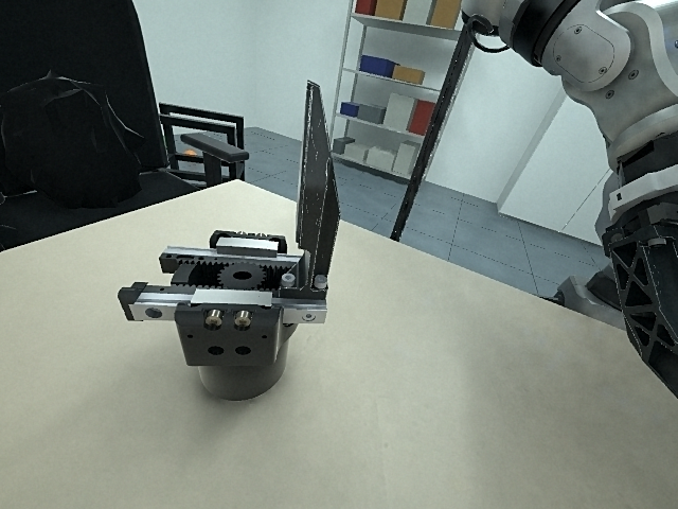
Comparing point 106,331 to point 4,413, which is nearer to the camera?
point 4,413

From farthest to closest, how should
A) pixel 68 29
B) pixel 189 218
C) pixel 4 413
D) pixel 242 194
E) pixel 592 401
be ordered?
pixel 68 29 > pixel 242 194 > pixel 189 218 > pixel 592 401 > pixel 4 413

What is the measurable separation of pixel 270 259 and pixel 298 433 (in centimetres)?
8.9

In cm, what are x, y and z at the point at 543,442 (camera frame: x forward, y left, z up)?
(15.1, -11.9, -10.9)

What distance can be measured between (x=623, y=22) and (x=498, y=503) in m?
0.287

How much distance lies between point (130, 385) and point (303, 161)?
148mm

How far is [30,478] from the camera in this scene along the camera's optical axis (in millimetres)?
103

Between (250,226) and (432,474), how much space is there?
0.251 m

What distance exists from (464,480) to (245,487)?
0.343 feet

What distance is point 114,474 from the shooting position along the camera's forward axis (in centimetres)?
10.8

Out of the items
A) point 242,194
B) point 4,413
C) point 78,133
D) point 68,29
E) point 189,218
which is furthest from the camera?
point 68,29

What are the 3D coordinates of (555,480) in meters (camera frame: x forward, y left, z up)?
(0.136, -0.113, -0.118)

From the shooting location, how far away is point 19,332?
0.148m

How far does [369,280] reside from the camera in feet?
0.798

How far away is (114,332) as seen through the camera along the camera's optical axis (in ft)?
0.518

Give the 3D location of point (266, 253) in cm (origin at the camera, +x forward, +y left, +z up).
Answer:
(13.3, 3.7, 0.0)

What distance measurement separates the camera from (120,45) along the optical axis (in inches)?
30.82

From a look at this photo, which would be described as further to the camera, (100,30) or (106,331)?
(100,30)

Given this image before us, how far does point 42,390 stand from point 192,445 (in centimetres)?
8.0

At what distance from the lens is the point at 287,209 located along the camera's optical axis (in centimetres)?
33.0

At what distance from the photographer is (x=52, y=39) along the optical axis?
0.716 metres

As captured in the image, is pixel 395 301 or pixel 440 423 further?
pixel 395 301

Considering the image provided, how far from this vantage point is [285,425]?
134 mm
